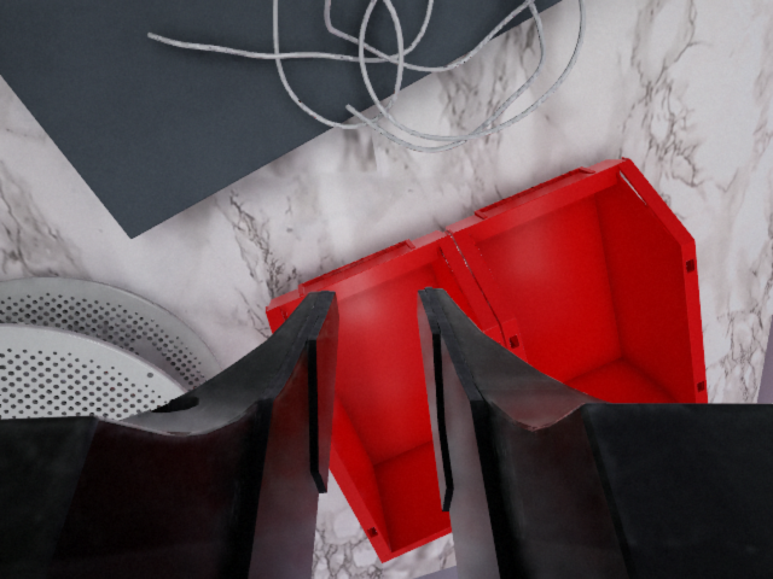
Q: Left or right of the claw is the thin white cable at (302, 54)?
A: Left
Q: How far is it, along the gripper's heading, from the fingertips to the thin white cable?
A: 5.7 inches
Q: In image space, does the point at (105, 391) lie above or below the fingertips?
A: Below
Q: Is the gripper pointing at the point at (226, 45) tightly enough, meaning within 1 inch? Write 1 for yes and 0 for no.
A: 0
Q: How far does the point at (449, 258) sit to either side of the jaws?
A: 1.7 inches right
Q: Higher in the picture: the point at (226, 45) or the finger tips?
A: The point at (226, 45)
